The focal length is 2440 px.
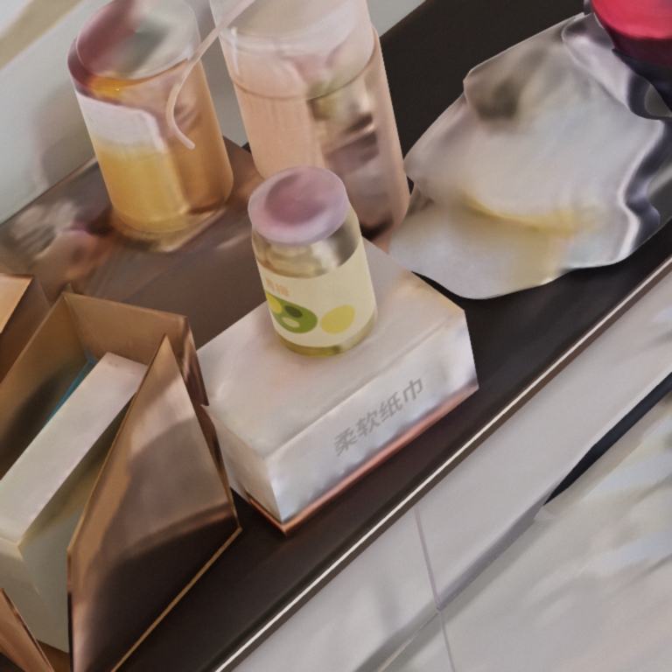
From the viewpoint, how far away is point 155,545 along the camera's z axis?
1593mm

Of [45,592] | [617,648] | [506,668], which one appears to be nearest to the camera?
[45,592]

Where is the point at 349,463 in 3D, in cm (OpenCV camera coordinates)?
(0.9, 8.6, 164.6)

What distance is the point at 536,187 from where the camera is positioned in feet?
5.65

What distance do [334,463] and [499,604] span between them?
25.7 centimetres

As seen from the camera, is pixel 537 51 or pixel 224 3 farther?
pixel 537 51

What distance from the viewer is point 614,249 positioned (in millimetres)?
1748

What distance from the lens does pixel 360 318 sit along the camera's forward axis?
162.1 cm

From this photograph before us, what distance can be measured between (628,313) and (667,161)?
114 millimetres

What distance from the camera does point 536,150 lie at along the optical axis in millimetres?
1735

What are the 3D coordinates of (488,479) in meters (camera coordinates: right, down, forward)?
(0.109, 0.102, 1.736)

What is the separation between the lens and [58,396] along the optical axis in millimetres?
1660

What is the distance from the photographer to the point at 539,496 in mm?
1800

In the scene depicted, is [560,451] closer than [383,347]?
No

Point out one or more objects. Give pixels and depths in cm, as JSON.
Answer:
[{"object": "plastic bag", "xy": [540, 160], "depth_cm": 173.0}]

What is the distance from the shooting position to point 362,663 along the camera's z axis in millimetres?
1725

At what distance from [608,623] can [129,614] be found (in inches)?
20.75

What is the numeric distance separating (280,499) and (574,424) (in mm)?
277
